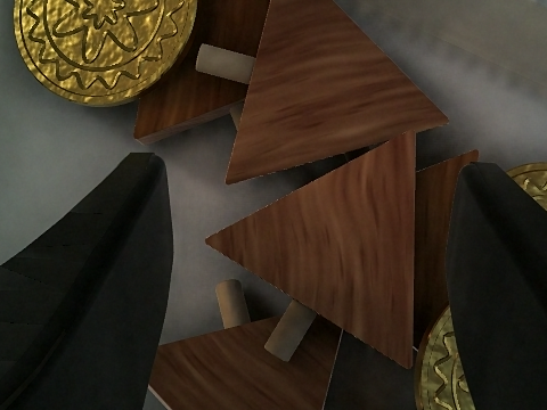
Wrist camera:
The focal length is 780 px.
How far from the camera would you say the wooden triangle at pixel [334, 93] is? Use inches. Answer in a sentence.
Answer:
I'd estimate 5.6 inches.
Need to know the nearer one: point [11, 325] or point [113, 155]. Tell me briefly.
Answer:
Point [11, 325].
Checking: how far is point [222, 108] from the wooden triangle at pixel [334, 93]? Use inches. Tell me briefly.
Answer:
~0.9 inches
Where along the depth axis is point [362, 264], counting from the camera? Use inches. Answer in a sentence.
Answer:
I'd say 5.5 inches.
